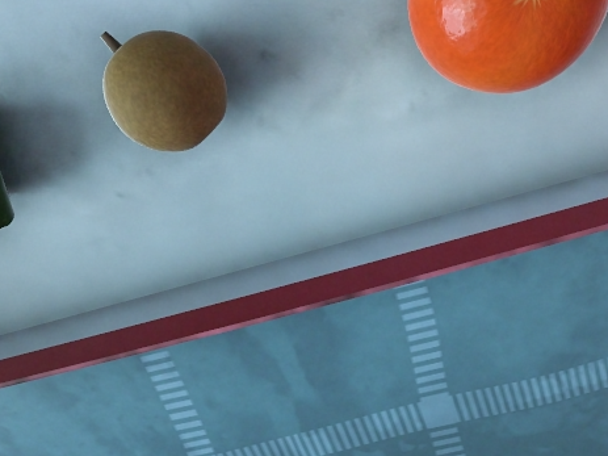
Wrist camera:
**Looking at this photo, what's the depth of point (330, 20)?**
13.8 cm

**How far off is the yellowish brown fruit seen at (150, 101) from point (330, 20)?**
5.2 cm

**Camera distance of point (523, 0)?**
9.9 cm

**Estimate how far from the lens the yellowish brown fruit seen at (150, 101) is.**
11.9 cm

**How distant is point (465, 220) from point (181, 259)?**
8.7 cm

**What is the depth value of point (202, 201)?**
16.0 cm

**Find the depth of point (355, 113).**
14.6 cm

